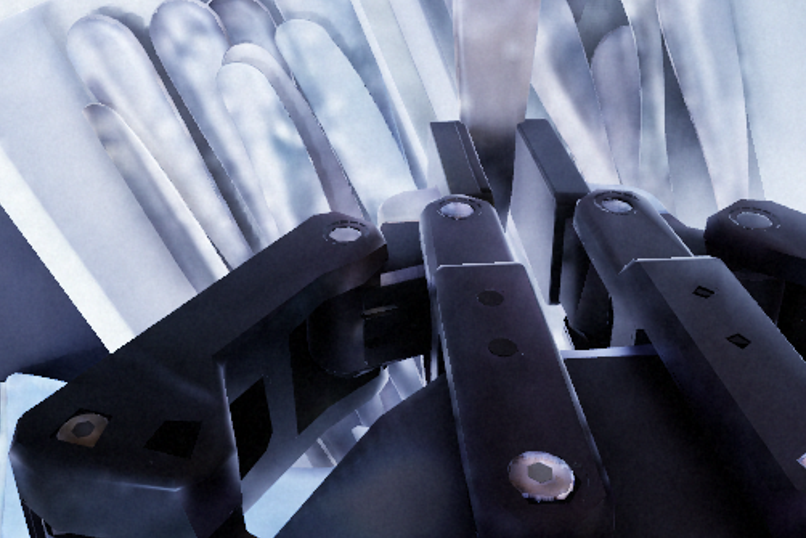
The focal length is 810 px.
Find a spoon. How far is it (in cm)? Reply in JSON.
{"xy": [699, 68], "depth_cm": 21.3}
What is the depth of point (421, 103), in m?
0.18
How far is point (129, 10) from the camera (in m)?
0.21
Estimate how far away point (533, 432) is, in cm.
7.5
